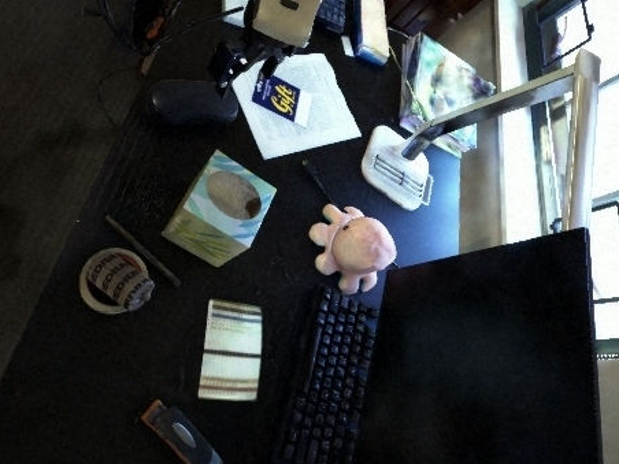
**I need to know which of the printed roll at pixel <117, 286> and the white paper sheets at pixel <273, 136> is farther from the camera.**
the white paper sheets

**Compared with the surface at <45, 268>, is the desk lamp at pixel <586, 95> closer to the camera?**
yes

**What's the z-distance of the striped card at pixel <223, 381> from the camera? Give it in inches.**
25.1 inches

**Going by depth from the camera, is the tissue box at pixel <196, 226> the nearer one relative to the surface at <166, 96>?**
yes

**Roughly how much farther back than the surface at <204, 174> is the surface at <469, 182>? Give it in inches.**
27.9 inches

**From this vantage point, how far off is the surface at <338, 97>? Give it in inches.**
38.2 inches

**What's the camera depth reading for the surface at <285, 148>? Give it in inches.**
33.1 inches

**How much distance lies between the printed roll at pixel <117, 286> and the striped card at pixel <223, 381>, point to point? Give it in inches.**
8.9 inches

